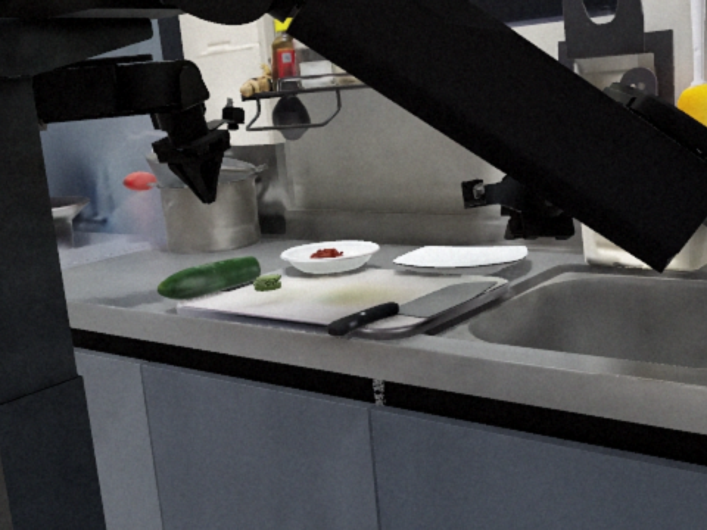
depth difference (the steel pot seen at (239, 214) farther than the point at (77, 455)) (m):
0.97
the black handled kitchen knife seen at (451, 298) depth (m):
1.10
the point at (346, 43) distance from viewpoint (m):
0.60
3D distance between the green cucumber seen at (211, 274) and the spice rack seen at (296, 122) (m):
0.43
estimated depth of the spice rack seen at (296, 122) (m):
1.56
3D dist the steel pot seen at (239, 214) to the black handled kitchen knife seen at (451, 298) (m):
0.67
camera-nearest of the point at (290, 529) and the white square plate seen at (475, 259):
point at (290, 529)
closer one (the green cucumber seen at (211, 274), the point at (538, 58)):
point at (538, 58)
